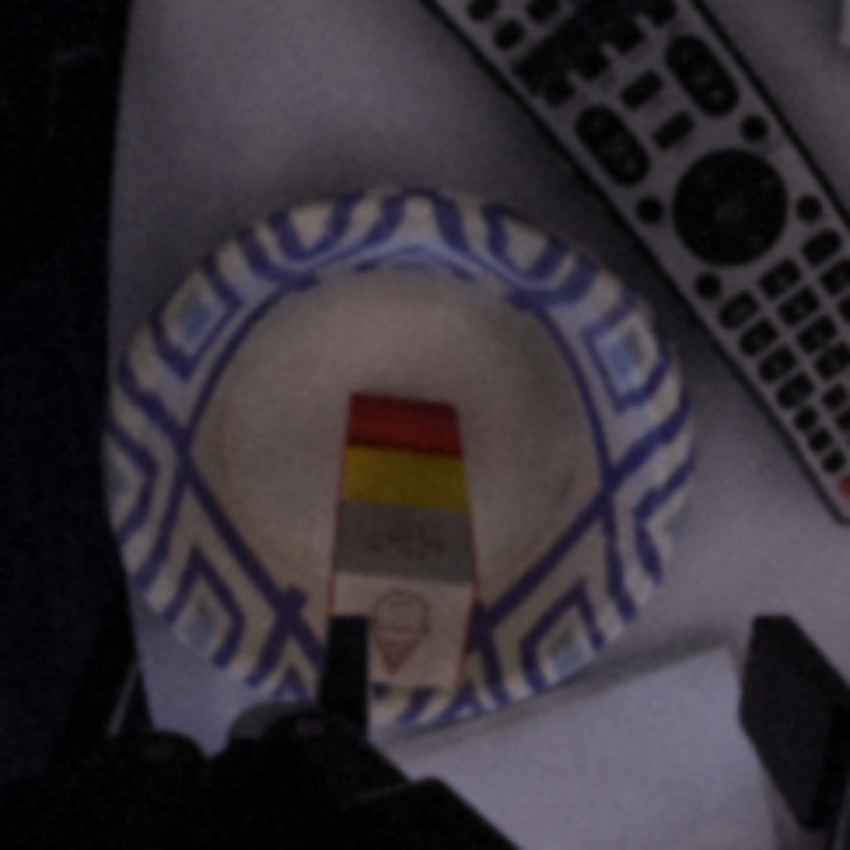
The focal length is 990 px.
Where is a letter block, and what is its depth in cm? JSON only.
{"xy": [400, 578], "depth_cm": 19.5}
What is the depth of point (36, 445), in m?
1.110
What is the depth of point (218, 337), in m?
0.241
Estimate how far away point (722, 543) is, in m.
0.296
